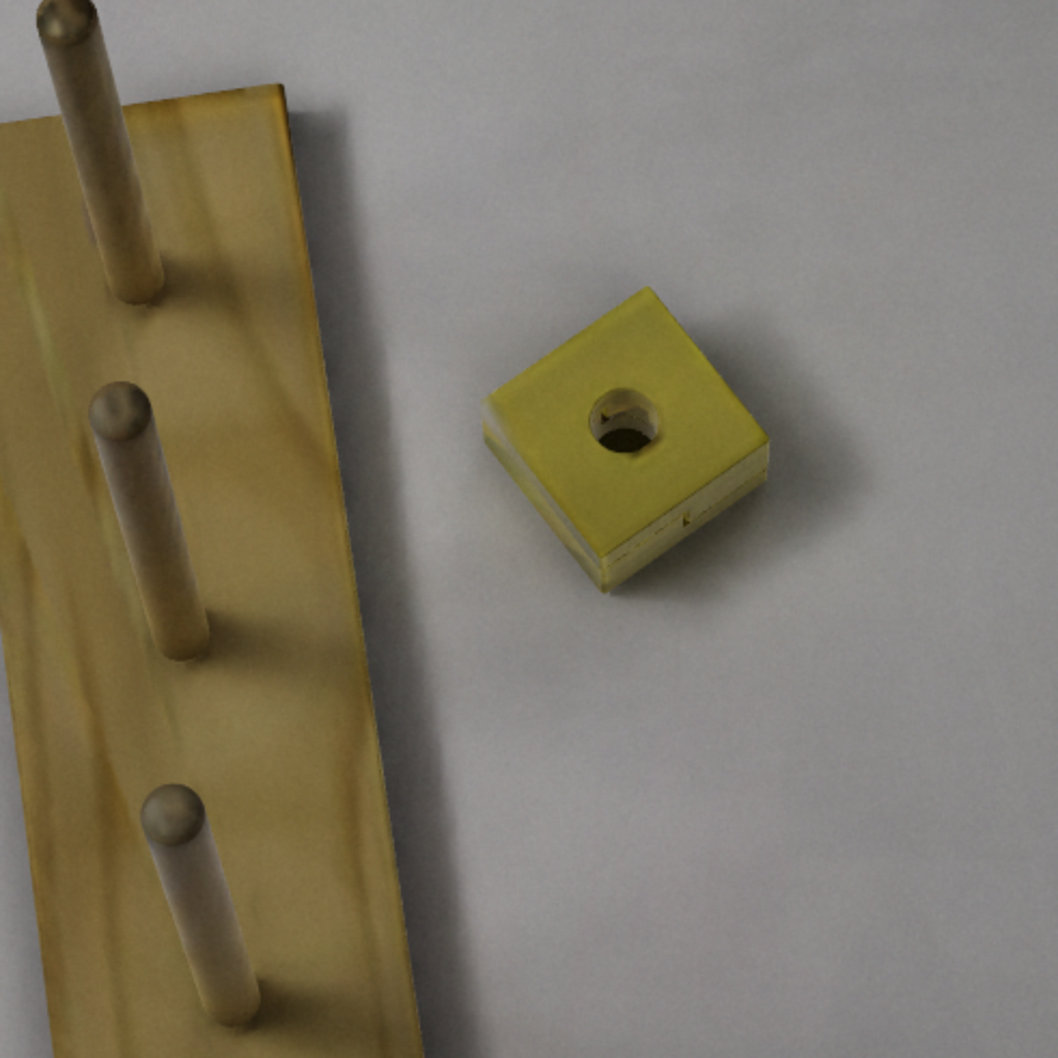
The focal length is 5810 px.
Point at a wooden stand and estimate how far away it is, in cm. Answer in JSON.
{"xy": [225, 776], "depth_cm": 139.1}
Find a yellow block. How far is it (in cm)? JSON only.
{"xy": [552, 453], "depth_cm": 139.9}
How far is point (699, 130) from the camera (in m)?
1.46
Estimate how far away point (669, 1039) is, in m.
1.38
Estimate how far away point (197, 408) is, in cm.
142.0
